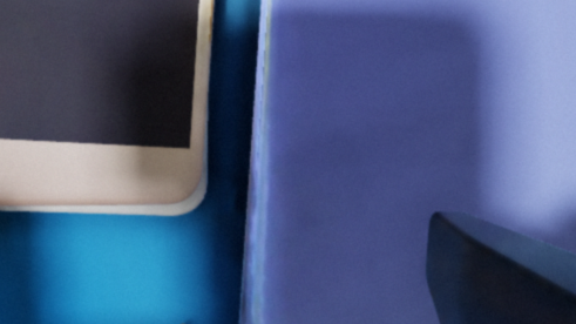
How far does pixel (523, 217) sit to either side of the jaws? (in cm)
right by 7.8 cm
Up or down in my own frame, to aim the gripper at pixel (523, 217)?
down
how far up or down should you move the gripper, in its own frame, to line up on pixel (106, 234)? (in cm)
down by 2.5 cm
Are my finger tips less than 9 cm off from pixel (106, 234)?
yes
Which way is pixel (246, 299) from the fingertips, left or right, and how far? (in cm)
right by 2.0 cm
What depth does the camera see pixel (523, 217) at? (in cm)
15.2 cm
